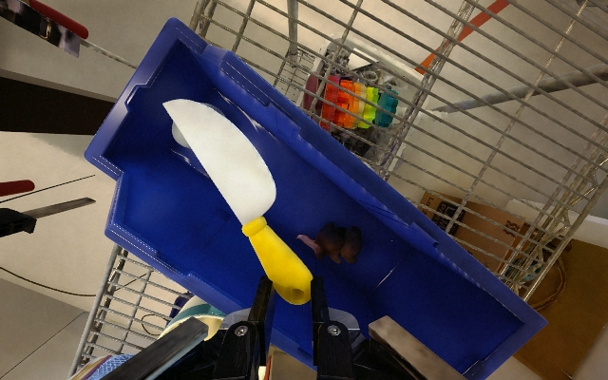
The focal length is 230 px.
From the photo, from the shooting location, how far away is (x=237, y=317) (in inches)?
3.96

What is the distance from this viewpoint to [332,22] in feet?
2.898

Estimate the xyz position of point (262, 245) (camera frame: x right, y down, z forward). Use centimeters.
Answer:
(-2.1, 2.9, 11.7)

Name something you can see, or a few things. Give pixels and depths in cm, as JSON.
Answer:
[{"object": "brown toy", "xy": [321, 246], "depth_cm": 26.2}, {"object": "toy knife", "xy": [203, 126], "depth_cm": 11.4}]

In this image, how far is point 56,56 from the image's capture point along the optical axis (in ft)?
2.839

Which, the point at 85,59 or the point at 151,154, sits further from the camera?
the point at 85,59

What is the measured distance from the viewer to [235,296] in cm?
16.6

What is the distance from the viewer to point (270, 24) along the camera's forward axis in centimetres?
87.5

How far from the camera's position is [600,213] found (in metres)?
1.091

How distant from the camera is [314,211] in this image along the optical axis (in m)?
0.283

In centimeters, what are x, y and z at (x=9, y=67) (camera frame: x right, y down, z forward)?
(-112.2, -46.4, 86.6)

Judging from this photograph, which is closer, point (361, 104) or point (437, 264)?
point (437, 264)

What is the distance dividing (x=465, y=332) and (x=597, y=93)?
4.832 ft

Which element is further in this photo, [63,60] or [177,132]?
[63,60]

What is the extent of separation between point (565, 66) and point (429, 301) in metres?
1.358

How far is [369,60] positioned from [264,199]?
0.223 m

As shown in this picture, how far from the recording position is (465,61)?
932 millimetres

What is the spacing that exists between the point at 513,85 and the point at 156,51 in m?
1.310
